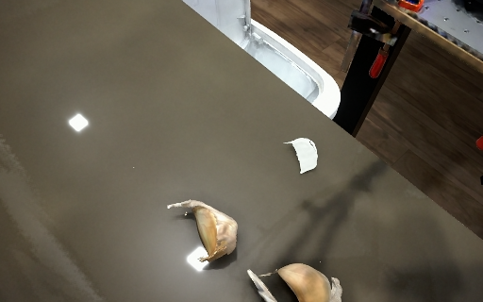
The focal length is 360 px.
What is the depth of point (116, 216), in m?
0.21
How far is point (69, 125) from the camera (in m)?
0.24
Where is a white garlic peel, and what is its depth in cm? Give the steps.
Location: (307, 160)
Endpoints: (296, 139), (313, 168)
Apparent size = √((313 - 296)² + (168 - 139)²) = 34 px
Real size ≈ 2.2 cm
Depth = focal length × real size / apparent size = 360 × 2.2 / 34 = 23.3 cm
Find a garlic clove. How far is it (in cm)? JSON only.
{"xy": [302, 286], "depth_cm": 17.6}
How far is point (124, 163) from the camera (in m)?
0.23
